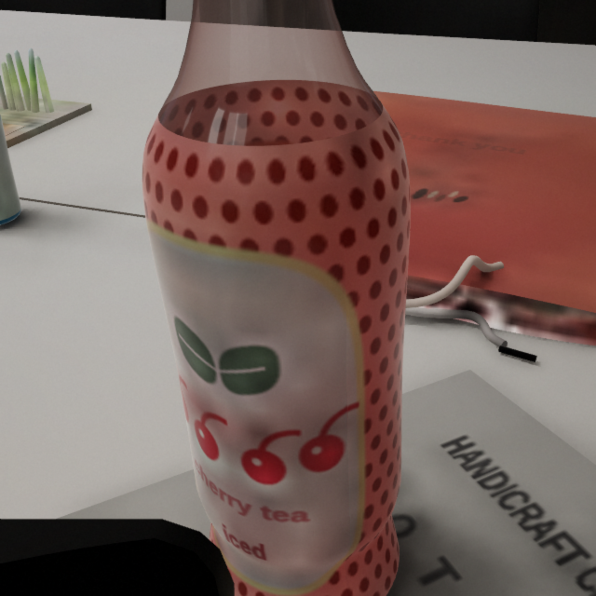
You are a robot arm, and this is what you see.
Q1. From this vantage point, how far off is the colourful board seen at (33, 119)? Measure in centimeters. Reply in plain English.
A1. About 67.7 centimeters.

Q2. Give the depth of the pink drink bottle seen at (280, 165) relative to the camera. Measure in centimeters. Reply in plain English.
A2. That's 13.3 centimeters.

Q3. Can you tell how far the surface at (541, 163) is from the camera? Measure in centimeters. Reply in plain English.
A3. It's about 55.2 centimeters away.

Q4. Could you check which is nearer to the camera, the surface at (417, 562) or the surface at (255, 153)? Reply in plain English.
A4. The surface at (255, 153) is nearer the lens.

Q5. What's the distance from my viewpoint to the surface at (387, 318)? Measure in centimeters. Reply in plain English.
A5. Depth: 16.0 centimeters.

